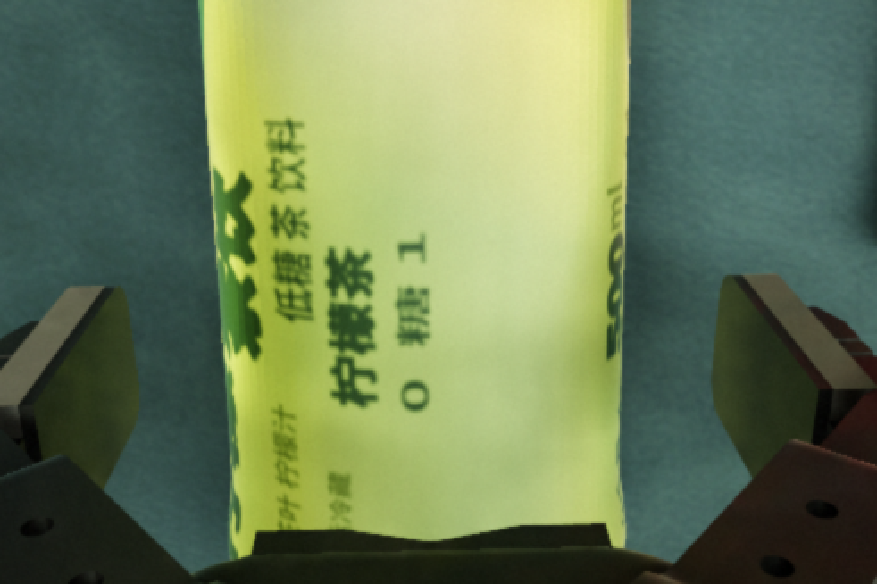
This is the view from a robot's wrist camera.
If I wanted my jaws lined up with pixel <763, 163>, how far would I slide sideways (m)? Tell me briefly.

Looks like 0.061 m right.

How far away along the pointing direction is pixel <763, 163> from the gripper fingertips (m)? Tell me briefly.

Around 0.033 m to go.

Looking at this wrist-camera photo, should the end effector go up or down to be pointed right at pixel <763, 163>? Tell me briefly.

In the picture, up.

